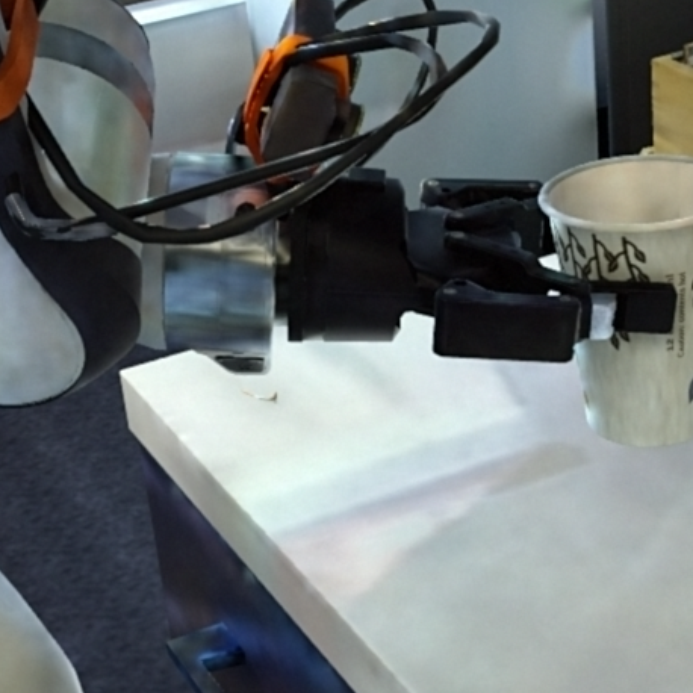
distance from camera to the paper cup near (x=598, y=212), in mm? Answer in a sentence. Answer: The paper cup near (x=598, y=212) appears at a camera distance of 847 mm.
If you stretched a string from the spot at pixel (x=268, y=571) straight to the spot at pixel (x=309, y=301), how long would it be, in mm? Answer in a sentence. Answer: The distance separating the spot at pixel (x=268, y=571) and the spot at pixel (x=309, y=301) is roughly 214 mm.
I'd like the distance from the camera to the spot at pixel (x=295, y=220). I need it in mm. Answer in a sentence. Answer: Measured from the camera, the spot at pixel (x=295, y=220) is 777 mm away.
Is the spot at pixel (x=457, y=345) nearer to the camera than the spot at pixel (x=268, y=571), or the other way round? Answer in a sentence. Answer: Of the spot at pixel (x=268, y=571) and the spot at pixel (x=457, y=345), nearest the camera position is the spot at pixel (x=457, y=345).
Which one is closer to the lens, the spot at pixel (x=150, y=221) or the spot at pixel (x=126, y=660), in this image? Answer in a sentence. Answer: Between the spot at pixel (x=150, y=221) and the spot at pixel (x=126, y=660), the lens is nearest to the spot at pixel (x=150, y=221).
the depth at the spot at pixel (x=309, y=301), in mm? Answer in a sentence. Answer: From the lens, the spot at pixel (x=309, y=301) is about 787 mm away.
